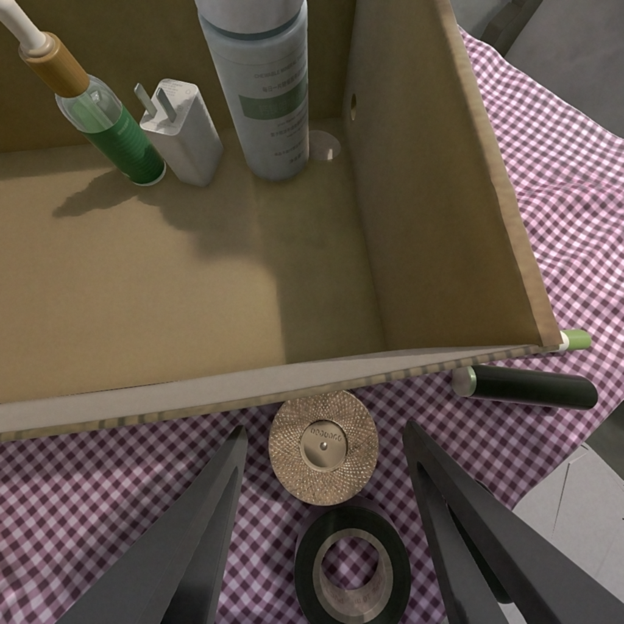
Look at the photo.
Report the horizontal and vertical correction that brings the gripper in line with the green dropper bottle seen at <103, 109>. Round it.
Left by 12 centimeters; up by 14 centimeters.
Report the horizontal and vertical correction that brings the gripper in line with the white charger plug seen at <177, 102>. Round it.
Left by 9 centimeters; up by 14 centimeters.
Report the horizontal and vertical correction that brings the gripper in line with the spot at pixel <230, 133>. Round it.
Left by 7 centimeters; up by 14 centimeters.
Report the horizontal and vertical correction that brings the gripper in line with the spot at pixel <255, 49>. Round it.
Left by 3 centimeters; up by 15 centimeters.
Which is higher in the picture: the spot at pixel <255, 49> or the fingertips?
In the picture, the spot at pixel <255, 49> appears higher than the fingertips.
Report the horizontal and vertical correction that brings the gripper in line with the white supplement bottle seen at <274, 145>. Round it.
Left by 3 centimeters; up by 12 centimeters.
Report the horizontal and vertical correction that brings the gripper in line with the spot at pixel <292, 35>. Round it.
Left by 1 centimeter; up by 16 centimeters.
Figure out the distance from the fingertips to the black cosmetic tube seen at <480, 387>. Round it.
10 centimeters.
